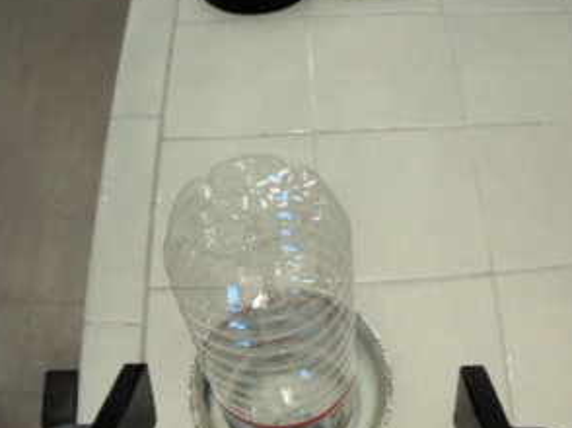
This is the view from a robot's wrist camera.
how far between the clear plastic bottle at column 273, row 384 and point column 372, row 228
19.9 cm
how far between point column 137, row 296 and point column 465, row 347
20.7 cm
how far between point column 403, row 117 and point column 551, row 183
11.6 cm
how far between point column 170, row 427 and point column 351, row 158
21.2 cm
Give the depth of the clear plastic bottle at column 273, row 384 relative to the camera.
20.9 cm
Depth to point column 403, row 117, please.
42.4 cm
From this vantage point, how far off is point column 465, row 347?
35.5 cm
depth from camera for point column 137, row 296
38.3 cm
